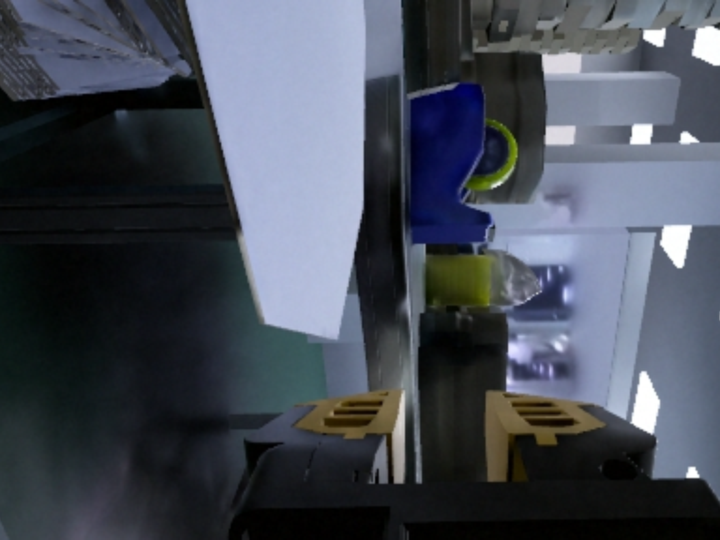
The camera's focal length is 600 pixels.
Operator: 70 millimetres forward along the gripper axis — would that still leave it short of the spot at (x=242, y=184)?
[A] Yes
[B] No
Robot: B
Operator: 300 millimetres forward along the gripper axis — would that still leave it short of the spot at (x=107, y=6)?
[A] No
[B] Yes
Robot: A
Operator: Is the spot at (x=107, y=6) on the gripper's right or left side?
[A] left
[B] right
Robot: A
